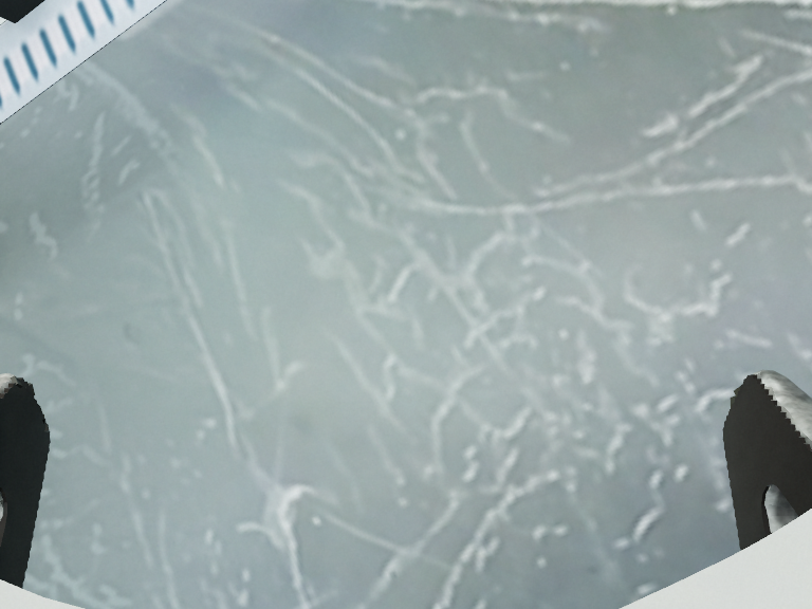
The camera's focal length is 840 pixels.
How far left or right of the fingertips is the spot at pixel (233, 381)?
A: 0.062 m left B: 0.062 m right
A
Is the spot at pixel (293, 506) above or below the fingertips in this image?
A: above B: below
B
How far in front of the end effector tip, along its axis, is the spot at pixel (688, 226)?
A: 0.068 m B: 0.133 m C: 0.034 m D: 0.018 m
B
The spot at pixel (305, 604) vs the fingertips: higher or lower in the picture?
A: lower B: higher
A
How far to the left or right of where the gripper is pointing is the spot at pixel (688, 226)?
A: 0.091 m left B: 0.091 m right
B
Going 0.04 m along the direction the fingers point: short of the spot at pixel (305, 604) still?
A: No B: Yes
B
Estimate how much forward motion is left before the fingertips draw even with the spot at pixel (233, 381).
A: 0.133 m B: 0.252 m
A
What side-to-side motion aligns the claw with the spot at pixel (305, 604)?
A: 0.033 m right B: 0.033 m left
B
